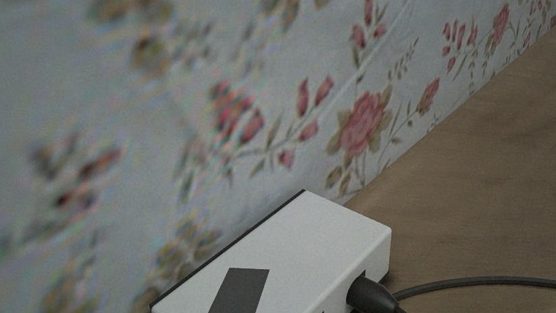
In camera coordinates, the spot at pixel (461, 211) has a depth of 41.3cm.
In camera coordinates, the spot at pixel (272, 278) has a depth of 30.3cm.
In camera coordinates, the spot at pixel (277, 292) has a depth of 29.4cm.
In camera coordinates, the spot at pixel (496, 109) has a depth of 55.4cm.
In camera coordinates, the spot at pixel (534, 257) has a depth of 36.6cm.
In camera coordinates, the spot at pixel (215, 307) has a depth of 28.6cm.
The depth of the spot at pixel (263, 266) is 31.2cm.
